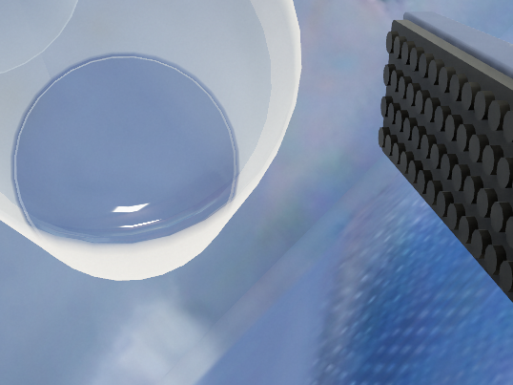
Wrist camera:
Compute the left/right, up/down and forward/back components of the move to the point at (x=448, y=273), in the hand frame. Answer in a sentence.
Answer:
The point at (x=448, y=273) is 6.0 cm to the right, 4.4 cm down and 1.8 cm forward.
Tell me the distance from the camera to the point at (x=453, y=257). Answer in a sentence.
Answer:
The point at (x=453, y=257) sits about 17.3 cm away.
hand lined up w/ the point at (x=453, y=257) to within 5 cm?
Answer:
Nope
